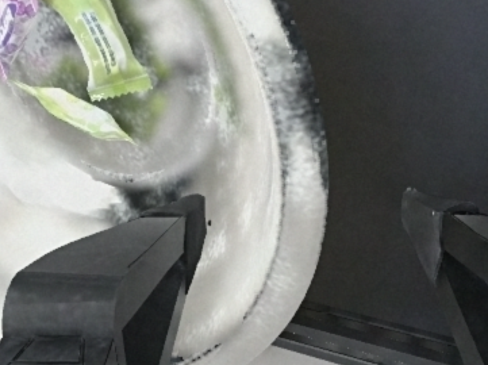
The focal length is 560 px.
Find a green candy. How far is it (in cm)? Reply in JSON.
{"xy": [107, 127], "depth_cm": 24.8}
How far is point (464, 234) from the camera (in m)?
0.13
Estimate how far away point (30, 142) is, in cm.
29.3
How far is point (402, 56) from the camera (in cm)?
21.3
